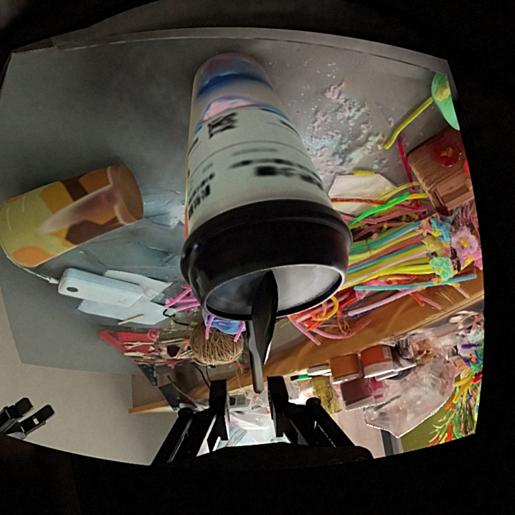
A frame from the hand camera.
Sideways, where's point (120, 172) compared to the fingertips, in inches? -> 4.4 to the left
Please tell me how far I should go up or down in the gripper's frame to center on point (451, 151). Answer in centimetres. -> 14.0 up
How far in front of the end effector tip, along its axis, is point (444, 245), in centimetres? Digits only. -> 14.6
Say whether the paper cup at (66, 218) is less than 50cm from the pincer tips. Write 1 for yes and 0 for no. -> 1
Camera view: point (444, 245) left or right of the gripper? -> right
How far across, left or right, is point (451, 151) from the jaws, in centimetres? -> 19.4 to the right
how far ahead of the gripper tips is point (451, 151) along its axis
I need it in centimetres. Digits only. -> 10.8
